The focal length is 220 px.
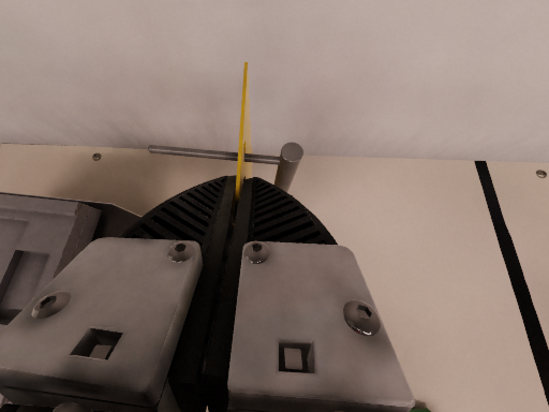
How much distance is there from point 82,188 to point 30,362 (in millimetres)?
380

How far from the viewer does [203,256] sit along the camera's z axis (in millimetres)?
70

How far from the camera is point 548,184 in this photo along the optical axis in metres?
0.380

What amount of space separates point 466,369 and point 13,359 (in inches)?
16.07

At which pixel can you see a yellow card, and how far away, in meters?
(239, 180), 0.105 meters

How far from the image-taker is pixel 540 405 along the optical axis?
301mm

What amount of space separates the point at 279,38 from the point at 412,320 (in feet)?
1.148

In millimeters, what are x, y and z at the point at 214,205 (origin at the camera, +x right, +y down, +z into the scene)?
(-27, -1, 93)

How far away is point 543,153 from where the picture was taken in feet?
1.185

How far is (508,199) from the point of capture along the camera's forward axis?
1.205ft

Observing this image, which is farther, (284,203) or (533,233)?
(533,233)

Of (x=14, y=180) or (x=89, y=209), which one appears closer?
(x=89, y=209)

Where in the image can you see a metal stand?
[287,170]

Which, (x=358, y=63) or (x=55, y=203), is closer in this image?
(x=55, y=203)

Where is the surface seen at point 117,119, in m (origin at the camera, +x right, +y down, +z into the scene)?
(-0.210, -0.114, 0.259)

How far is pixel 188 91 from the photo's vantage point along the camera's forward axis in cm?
21.7

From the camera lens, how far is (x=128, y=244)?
6.0 cm

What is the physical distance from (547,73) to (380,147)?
0.154 meters

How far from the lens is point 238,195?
104 mm
